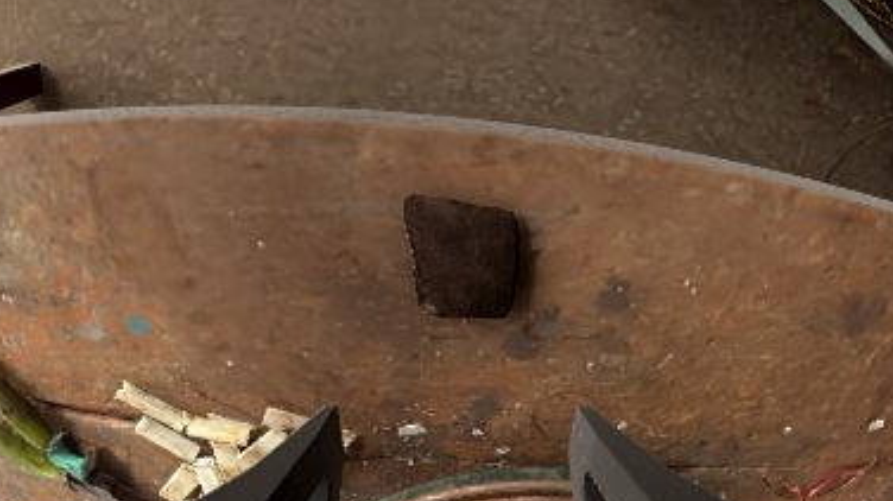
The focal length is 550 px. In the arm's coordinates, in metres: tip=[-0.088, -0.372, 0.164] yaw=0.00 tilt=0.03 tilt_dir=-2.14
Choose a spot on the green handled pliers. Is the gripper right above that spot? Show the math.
Green handled pliers: at (10, 407)
Spot straight below the gripper: (459, 265)
Gap right in the image: about -0.242 m
Gap up in the image: about -0.080 m
Image right, in the arm's axes = (cos(yaw), sin(yaw)) = (cos(0.00), sin(0.00)) = (1.000, 0.000)
Image up, in the arm's axes = (-sin(yaw), cos(yaw)) = (0.000, 1.000)
Move = gap right * image right + gap up * image up = -0.242 * (1.000, 0.000) + (-0.080) * (0.000, 1.000) = (-0.242, -0.080) m
New position = tip + move = (-0.088, -0.372) + (-0.242, -0.080) = (-0.330, -0.452) m
Length of the move = sqrt((-0.242)^2 + (-0.080)^2) = 0.255 m
Lined up (within 0.02 m)? 0.255 >= 0.02, so no
